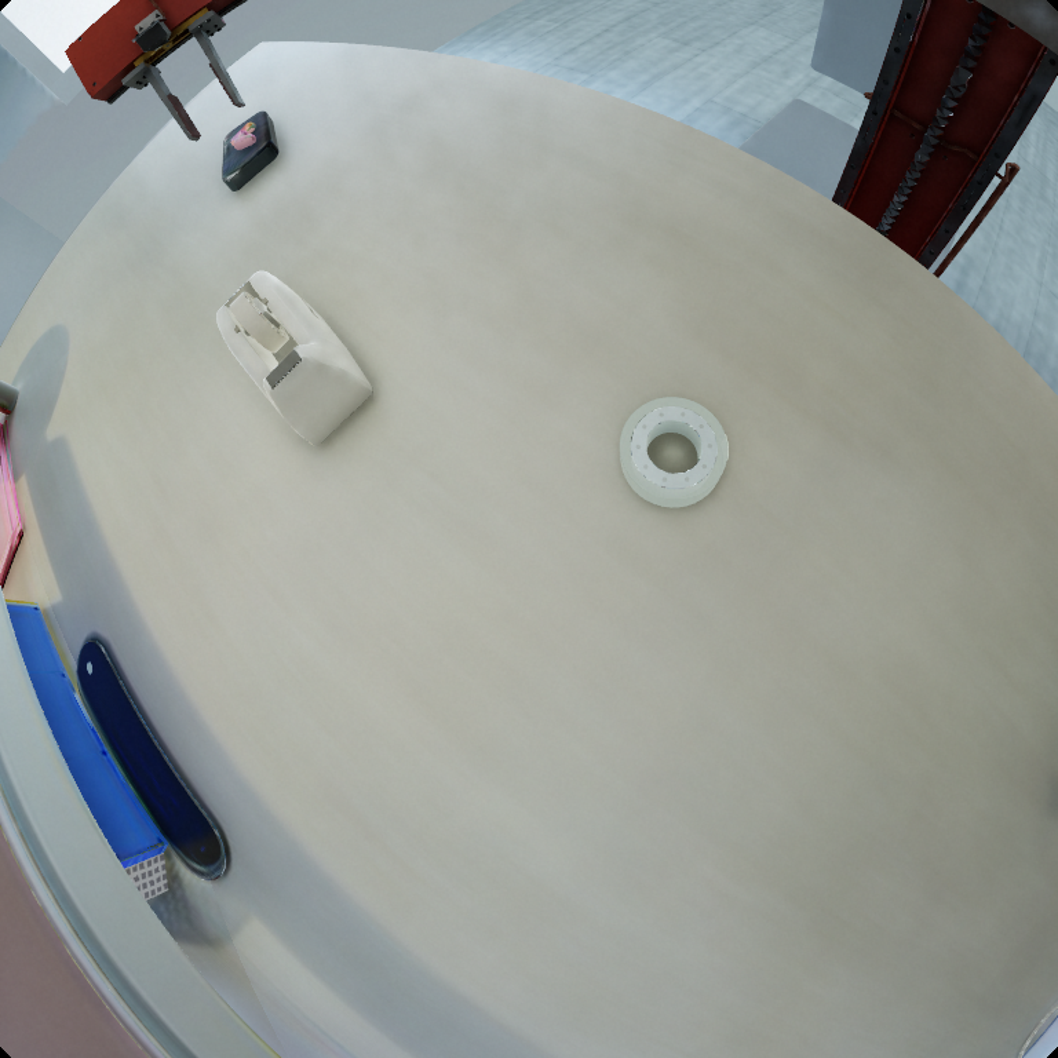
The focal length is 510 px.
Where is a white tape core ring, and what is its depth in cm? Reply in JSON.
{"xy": [270, 334], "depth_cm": 24.5}
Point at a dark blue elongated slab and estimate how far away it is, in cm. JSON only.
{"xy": [181, 809], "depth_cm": 25.1}
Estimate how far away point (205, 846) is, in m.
0.244
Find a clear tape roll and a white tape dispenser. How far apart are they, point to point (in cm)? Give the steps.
Clear tape roll: pixel (642, 469), depth ≈ 22.3 cm
White tape dispenser: pixel (317, 365), depth ≈ 23.0 cm
Difference across the image ≈ 16.5 cm
Depth difference = 23.0 - 22.3 = 0.7 cm
Total distance = sqrt(difference across the image^2 + depth difference^2) = sqrt(16.5^2 + 0.7^2) = 16.5 cm
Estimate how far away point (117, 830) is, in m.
0.221
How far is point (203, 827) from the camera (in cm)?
24.6
